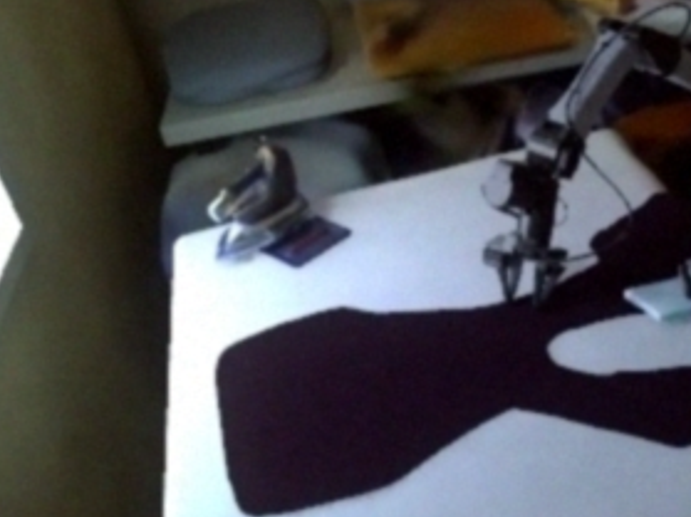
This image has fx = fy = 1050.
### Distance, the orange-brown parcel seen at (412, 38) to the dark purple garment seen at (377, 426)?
about 4.3 feet

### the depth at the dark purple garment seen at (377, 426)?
about 5.0 feet

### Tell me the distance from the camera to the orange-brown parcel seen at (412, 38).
about 8.3 feet

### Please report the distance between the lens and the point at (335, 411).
about 5.1 feet

